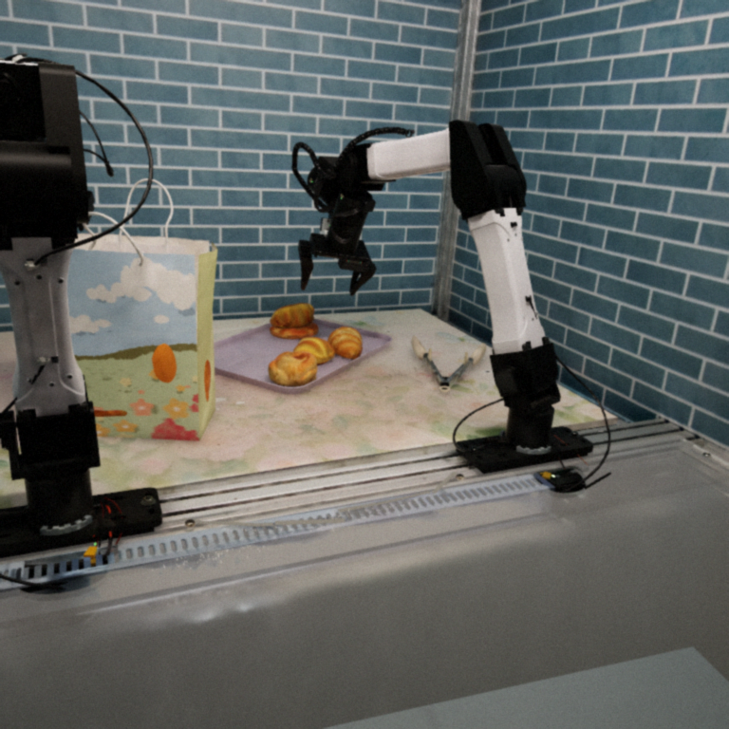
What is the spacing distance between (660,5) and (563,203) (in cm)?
35.7

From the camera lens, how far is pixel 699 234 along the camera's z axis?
0.984 metres

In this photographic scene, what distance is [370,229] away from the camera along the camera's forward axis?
156.3 centimetres

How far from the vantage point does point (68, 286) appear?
824mm

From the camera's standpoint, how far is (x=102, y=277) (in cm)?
81.8

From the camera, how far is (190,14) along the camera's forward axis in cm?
125.5

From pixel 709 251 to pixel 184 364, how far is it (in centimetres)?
79.4

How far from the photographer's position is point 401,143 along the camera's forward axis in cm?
96.3

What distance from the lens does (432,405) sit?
107.6 cm

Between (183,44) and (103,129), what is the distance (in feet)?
0.761

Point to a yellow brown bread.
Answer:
(294, 317)

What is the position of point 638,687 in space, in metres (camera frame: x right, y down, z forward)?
(0.227, 0.268, 0.530)

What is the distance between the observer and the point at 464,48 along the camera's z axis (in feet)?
4.847

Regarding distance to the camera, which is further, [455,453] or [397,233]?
[397,233]

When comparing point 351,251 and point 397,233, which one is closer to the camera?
point 351,251

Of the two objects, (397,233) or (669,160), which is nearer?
(669,160)

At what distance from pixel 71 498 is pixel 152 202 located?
33.61 inches

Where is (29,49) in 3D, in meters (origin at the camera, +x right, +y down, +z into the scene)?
(-0.616, -0.580, 1.177)
